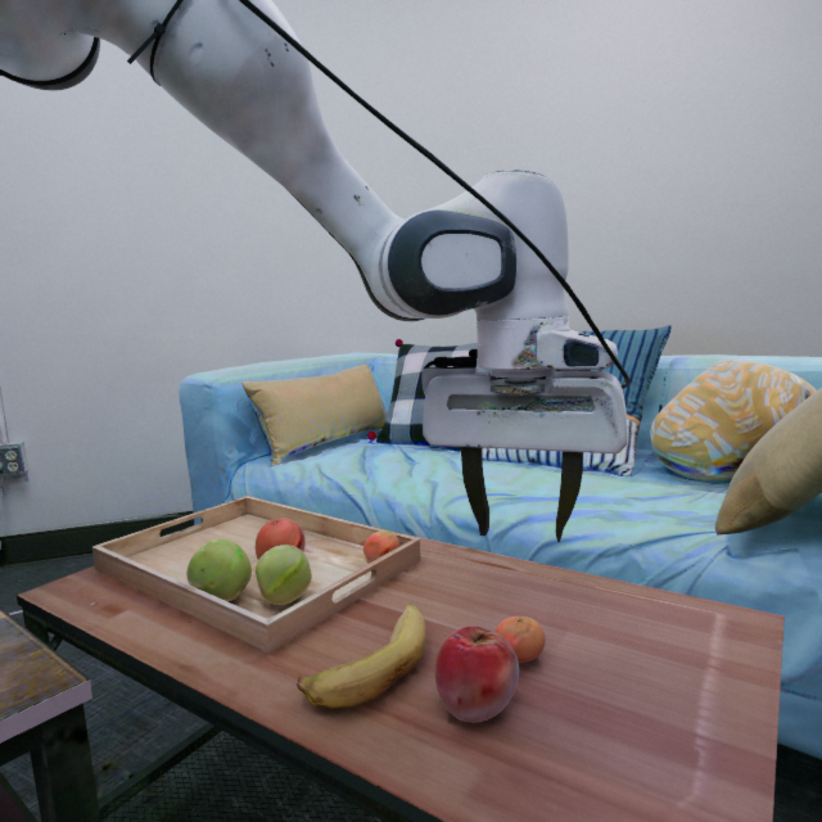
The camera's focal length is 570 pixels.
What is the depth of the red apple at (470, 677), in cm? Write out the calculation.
Actual size ≈ 7.9 cm
Endpoints: (444, 703), (507, 641)
Size in pixels = √((507 - 444)² + (703 - 641)²) = 88 px
Distance from the camera = focal length · actual size / size in pixels = 570 · 7.9 / 88 = 51.2 cm
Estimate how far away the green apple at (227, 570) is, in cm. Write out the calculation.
Actual size ≈ 7.8 cm
Endpoints: (194, 554), (248, 581)
Size in pixels = √((248 - 194)² + (581 - 554)²) = 60 px
Distance from the camera = focal length · actual size / size in pixels = 570 · 7.8 / 60 = 74.1 cm
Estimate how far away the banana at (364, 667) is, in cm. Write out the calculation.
Actual size ≈ 14.2 cm
Endpoints: (312, 703), (425, 628)
Size in pixels = √((425 - 312)² + (703 - 628)²) = 136 px
Distance from the camera = focal length · actual size / size in pixels = 570 · 14.2 / 136 = 59.5 cm
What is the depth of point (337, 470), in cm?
145.2
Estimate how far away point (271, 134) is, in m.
0.478
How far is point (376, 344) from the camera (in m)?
2.451
